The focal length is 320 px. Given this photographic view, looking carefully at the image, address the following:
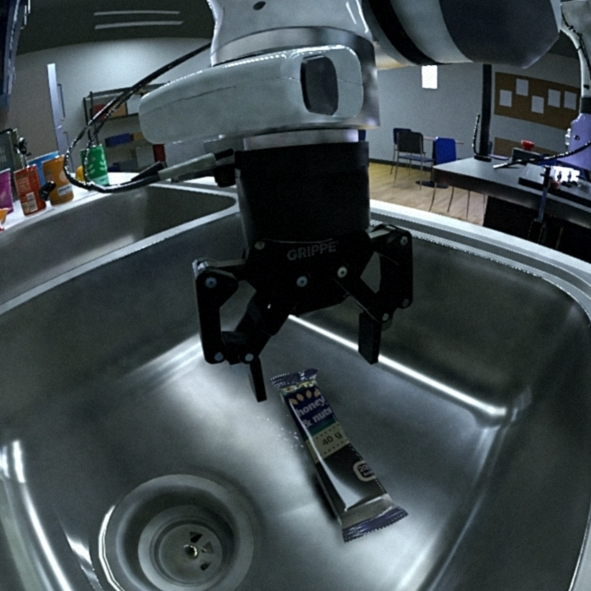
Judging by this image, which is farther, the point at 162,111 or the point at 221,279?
the point at 221,279

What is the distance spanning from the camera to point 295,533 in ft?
0.577

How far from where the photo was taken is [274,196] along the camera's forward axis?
0.487ft

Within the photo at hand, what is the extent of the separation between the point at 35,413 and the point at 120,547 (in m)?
0.150

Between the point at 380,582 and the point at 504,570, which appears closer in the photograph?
the point at 504,570

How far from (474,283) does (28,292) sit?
394mm

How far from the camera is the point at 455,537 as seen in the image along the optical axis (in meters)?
0.151

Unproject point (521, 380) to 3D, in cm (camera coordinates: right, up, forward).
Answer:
(20.2, -7.5, 23.3)

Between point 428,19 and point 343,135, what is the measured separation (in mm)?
91

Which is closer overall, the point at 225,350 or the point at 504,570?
the point at 504,570

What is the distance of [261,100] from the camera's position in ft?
0.266

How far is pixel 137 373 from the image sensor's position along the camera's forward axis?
291 mm

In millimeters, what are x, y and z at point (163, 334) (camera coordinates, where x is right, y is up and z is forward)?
(-138, -40, 319)

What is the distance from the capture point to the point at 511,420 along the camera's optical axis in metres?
0.220

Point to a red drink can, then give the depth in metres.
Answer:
(24, 182), 0.459 metres

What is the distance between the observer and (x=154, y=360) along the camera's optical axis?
306 mm

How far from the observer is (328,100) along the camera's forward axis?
0.342ft

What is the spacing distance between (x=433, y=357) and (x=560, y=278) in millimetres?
144

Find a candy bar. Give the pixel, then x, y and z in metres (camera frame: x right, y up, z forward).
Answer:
(352,494), at (0.039, -0.132, 0.184)
